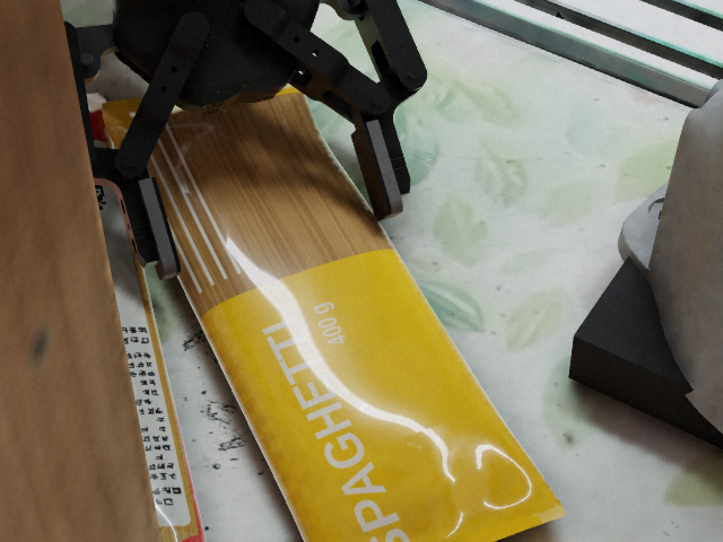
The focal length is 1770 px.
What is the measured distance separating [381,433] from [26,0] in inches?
11.66

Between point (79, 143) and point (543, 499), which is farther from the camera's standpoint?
point (543, 499)

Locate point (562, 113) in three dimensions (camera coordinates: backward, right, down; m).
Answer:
(-0.769, 0.087, -0.068)

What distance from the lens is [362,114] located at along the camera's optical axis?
70.2 centimetres

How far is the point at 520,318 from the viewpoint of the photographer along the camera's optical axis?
27.31 inches

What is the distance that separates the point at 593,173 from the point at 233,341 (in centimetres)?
17.8

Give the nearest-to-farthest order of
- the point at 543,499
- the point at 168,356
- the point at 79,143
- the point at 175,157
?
the point at 79,143 < the point at 543,499 < the point at 168,356 < the point at 175,157

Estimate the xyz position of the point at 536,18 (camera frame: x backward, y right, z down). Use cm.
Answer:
(-81.0, 8.0, -11.6)

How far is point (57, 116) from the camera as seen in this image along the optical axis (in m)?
0.403

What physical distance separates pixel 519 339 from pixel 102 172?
173mm

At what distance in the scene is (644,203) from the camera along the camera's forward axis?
691 millimetres

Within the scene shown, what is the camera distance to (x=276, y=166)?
727 mm

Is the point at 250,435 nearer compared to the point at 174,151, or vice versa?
the point at 250,435

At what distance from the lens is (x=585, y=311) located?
69.6 centimetres

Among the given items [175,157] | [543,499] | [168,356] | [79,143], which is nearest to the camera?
[79,143]

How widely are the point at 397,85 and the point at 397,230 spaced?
0.199 ft

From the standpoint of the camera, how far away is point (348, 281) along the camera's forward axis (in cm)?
68.4

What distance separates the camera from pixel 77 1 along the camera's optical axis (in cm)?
82.1

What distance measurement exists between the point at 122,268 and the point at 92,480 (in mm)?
218

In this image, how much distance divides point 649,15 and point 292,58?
0.201m

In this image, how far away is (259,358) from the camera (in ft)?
2.168

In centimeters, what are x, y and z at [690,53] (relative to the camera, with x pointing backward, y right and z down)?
(-79.4, 14.8, -9.8)
